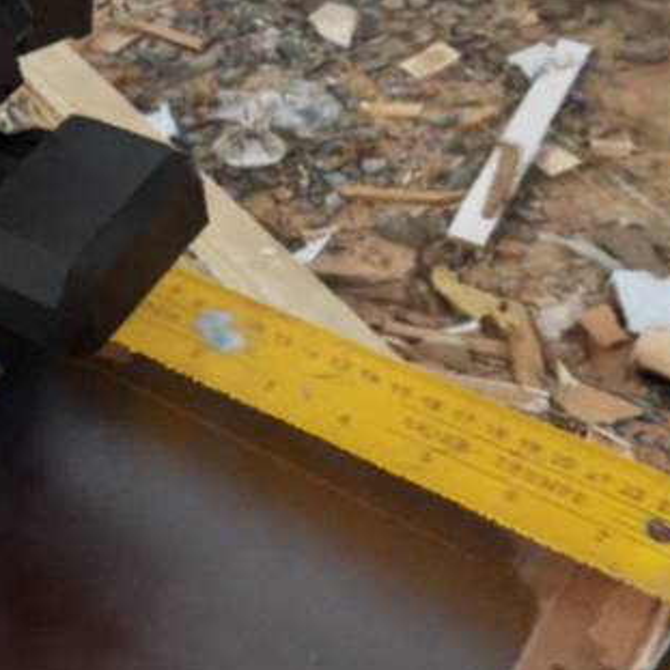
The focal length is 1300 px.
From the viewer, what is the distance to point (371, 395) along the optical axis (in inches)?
16.00

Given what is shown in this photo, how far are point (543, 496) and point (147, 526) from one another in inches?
4.55

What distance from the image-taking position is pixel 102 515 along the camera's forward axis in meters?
0.40

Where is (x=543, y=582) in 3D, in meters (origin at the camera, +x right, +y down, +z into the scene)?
(0.059, 0.071, 0.399)

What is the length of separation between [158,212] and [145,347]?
3.98 inches

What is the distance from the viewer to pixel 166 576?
384 millimetres

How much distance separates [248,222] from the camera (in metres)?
1.22

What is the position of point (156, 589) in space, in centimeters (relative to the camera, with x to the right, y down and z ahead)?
(-5.2, 7.3, 38.1)

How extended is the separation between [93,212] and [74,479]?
4.71 inches

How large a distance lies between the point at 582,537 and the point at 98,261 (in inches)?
6.19

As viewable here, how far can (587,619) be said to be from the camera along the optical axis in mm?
390

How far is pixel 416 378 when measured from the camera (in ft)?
1.35

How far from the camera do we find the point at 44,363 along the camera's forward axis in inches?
17.16

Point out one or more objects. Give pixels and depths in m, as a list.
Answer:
- wooden offcut [668,363]: 1.209 m

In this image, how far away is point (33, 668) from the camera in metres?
0.36
